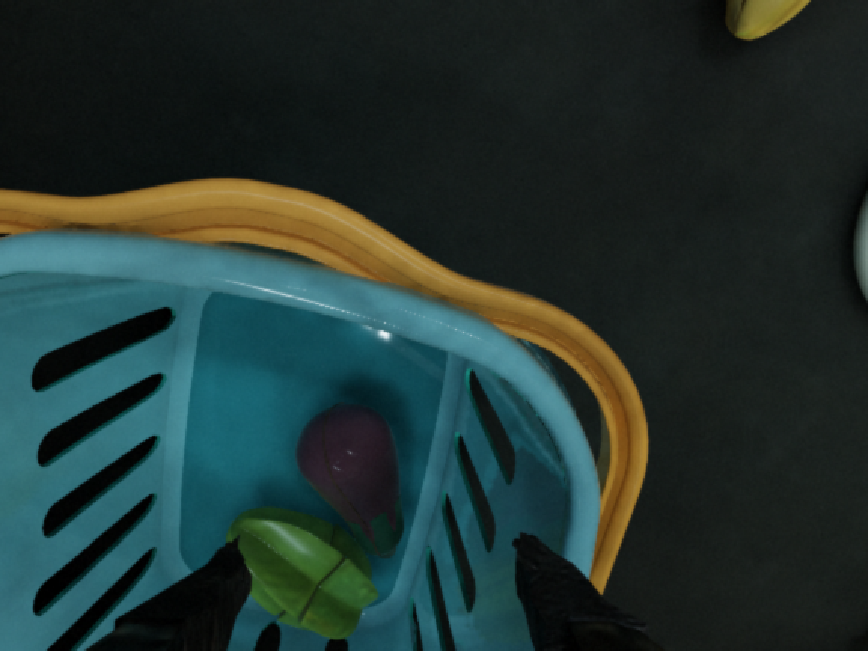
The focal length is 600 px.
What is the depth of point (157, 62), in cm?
23.7
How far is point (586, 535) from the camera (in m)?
0.145
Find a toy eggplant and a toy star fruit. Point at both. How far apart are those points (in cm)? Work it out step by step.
Toy eggplant: at (356, 446), depth ~ 23.8 cm
Toy star fruit: at (270, 553), depth ~ 26.0 cm
Difference in the image plane ~ 6.5 cm
Depth difference = 26.0 - 23.8 = 2.2 cm
Total distance = sqrt(difference in the image plane**2 + depth difference**2) = sqrt(6.5**2 + 2.2**2) = 6.9 cm
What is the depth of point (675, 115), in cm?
23.7
